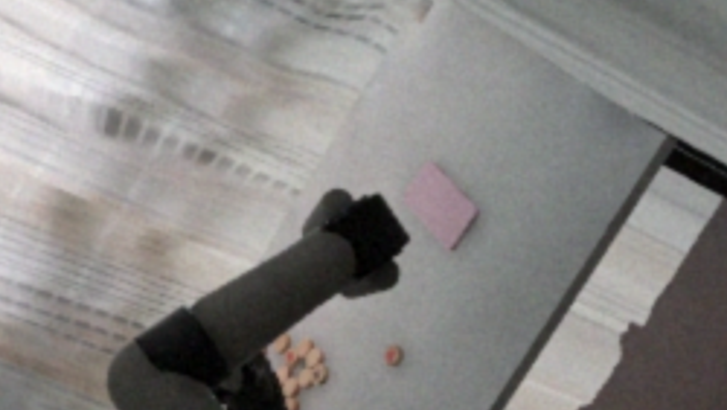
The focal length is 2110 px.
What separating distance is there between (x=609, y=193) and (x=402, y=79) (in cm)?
44.4

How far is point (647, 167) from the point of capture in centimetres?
239.5

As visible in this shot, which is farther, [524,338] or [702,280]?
[702,280]

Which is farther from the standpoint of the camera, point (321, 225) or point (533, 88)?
point (533, 88)

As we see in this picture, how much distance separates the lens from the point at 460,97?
2674 millimetres

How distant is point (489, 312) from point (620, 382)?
85.1cm

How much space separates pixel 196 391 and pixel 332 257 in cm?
19.7

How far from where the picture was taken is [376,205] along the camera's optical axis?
84.39 inches

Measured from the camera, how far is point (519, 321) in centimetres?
246.2

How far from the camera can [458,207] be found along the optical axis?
8.514 feet

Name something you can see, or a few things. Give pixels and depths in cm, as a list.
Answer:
- pink slab [455,216]: 259.4 cm

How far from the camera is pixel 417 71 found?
2.757 m

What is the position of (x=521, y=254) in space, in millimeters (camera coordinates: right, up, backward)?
(187, -58, -2496)

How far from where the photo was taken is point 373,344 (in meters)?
2.638

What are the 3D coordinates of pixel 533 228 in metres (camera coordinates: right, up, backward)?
(0.200, -0.028, -2.497)

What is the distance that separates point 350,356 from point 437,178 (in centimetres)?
25.0

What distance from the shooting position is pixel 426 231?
2637mm
